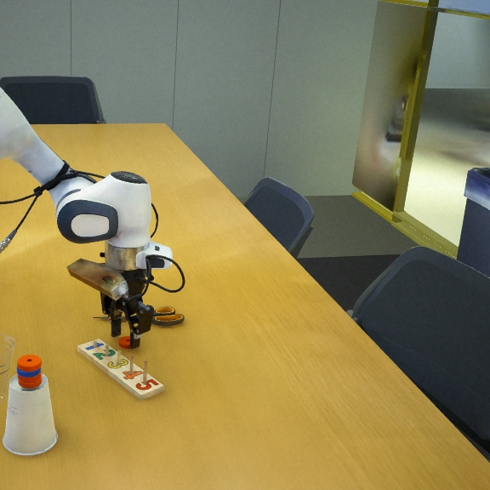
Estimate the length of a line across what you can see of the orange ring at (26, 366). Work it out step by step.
Actual size ~ 3.8 cm
Opposite edges: (17, 363), (41, 363)
Size in the image = 41 - 17 = 24 px
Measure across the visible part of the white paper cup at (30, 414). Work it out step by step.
Actual size ~ 7.2 cm
Opposite edges: (6, 415), (52, 414)
Size in the image = sqrt((52 - 6)**2 + (415 - 414)**2) = 46 px
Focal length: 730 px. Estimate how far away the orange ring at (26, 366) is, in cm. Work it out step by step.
Depth = focal length * actual size / size in the image = 730 * 3.8 / 24 = 115.6 cm
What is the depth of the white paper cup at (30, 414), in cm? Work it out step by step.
Depth = focal length * actual size / size in the image = 730 * 7.2 / 46 = 114.3 cm
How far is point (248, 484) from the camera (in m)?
1.119
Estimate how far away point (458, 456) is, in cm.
120.5
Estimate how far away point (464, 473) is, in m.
1.165
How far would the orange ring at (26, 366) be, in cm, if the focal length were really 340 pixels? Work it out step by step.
Depth = focal length * actual size / size in the image = 340 * 3.8 / 24 = 53.8 cm
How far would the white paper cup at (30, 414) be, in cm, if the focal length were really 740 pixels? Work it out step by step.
Depth = focal length * actual size / size in the image = 740 * 7.2 / 46 = 115.8 cm
